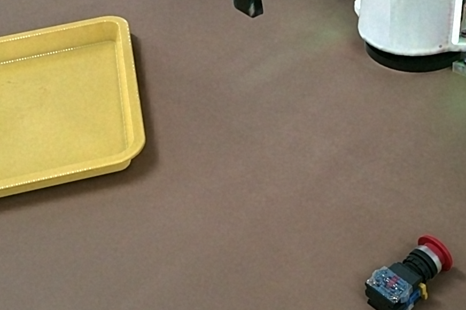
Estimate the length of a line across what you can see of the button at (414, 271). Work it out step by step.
Actual size ≈ 8.4 cm
Edges: (374, 308), (444, 245)
Size in pixels = √((444 - 374)² + (308 - 245)²) = 94 px
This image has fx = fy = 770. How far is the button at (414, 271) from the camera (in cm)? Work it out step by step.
Depth = focal length · actual size / size in pixels = 770 · 8.4 / 94 = 68.8 cm
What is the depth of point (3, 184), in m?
0.831
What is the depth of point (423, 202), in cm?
78.7
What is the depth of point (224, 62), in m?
1.039
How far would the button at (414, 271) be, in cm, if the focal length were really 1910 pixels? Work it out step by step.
Depth = focal length · actual size / size in pixels = 1910 · 8.4 / 94 = 170.7 cm
